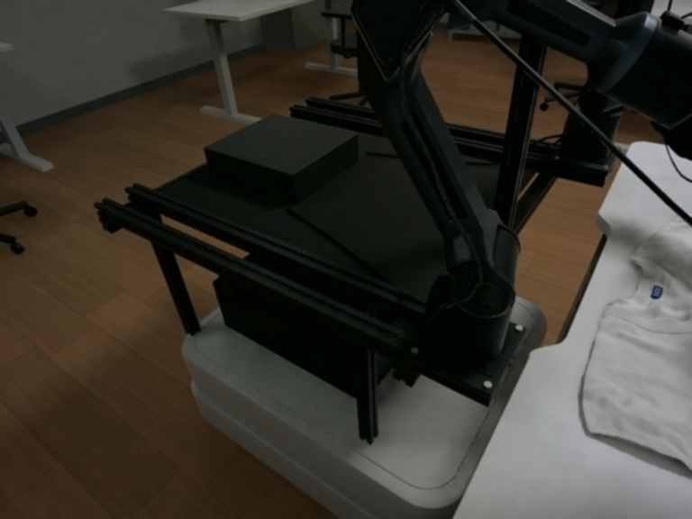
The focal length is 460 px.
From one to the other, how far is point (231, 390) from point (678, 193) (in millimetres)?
1063

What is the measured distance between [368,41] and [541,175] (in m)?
0.749

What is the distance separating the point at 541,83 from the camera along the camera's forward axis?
284 millimetres

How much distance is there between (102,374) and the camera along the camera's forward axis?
160.7 centimetres

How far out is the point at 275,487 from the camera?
4.140 ft

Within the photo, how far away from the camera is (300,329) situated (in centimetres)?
103.2

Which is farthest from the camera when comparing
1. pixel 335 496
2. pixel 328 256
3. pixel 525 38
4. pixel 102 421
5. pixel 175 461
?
pixel 102 421

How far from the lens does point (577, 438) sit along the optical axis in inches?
20.91

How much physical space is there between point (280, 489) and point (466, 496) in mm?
907

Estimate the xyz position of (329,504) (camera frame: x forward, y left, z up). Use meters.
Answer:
(1.104, 0.040, -0.584)

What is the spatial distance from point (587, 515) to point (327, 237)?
55.1 centimetres

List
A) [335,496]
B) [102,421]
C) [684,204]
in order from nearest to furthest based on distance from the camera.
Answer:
1. [684,204]
2. [335,496]
3. [102,421]

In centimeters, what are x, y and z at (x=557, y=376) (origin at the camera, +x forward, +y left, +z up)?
(60.0, -27.4, -15.1)

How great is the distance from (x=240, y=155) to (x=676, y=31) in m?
0.796

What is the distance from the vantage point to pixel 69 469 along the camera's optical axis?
133.5 cm

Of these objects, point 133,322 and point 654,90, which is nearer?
point 654,90

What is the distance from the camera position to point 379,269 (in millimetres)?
756

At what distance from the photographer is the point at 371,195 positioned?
37.32 inches

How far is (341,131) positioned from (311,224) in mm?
292

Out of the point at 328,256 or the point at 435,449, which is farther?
the point at 435,449

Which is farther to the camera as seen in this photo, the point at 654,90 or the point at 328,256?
the point at 328,256

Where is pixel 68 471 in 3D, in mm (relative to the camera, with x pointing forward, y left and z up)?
(1331, 800, -611)

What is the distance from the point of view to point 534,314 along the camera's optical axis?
4.053 feet
